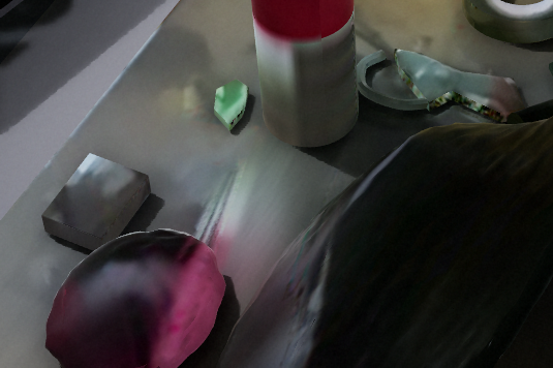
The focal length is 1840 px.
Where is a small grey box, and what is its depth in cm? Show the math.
Pixel: (106, 184)
Edges: (68, 240), (124, 166)
Size in pixels = √((124 − 68)² + (240 − 166)²) = 93 px
Real size ≈ 5.0 cm
Depth = focal length × real size ÷ size in pixels = 1840 × 5.0 ÷ 93 = 98.9 cm
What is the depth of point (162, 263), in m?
0.911
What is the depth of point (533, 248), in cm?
70.6
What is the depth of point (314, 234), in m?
0.899
